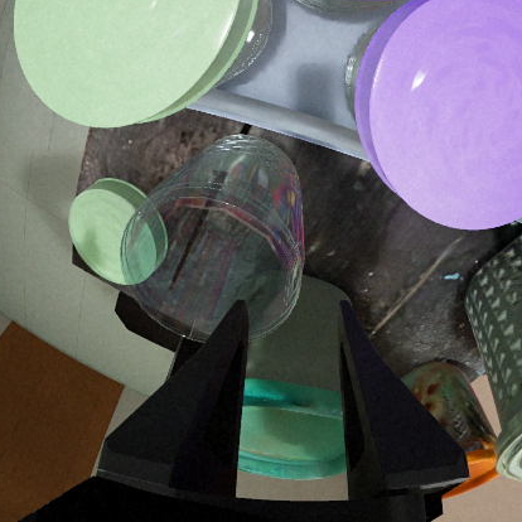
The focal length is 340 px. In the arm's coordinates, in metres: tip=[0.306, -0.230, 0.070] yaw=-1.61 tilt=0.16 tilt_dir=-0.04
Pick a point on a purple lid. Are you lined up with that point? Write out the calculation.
Purple lid: at (445, 135)
Going straight down, the gripper lands at: (294, 274)
Gap right in the image ≈ 0.053 m
Gap up in the image ≈ 0.066 m
Image right, in the arm's axes = (cos(yaw), sin(yaw)) = (cos(-1.61), sin(-1.61)) = (-0.039, -0.999)
Image up, in the arm's axes = (-sin(yaw), cos(yaw)) = (0.999, -0.039)
Move = gap right × image right + gap up × image up = 0.053 × (-0.039, -0.999) + 0.066 × (0.999, -0.039) = (0.064, -0.056) m
Target = tip + move = (0.306, -0.230) + (0.064, -0.056) = (0.370, -0.286) m
Length of the move = √(0.064² + (-0.056)²) = 0.085 m
Lined up (within 0.02 m)? 0.085 ≥ 0.02, so no
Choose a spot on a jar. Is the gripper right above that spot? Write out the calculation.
Jar: at (179, 267)
Going straight down, the gripper lands at: (294, 274)
Gap right in the image ≈ -0.077 m
Gap up in the image ≈ -0.031 m, after correcting for the viewing angle (in raw pixels, the point is above the landing spot)
Image right, in the arm's axes = (cos(yaw), sin(yaw)) = (cos(-1.61), sin(-1.61)) = (-0.039, -0.999)
Image up, in the arm's axes = (-sin(yaw), cos(yaw)) = (0.999, -0.039)
Move = gap right × image right + gap up × image up = -0.077 × (-0.039, -0.999) + (-0.031) × (0.999, -0.039) = (-0.028, 0.078) m
Target = tip + move = (0.306, -0.230) + (-0.028, 0.078) = (0.278, -0.152) m
Length of the move = √((-0.028)² + 0.078²) = 0.083 m
Lined up (within 0.02 m)? 0.083 ≥ 0.02, so no
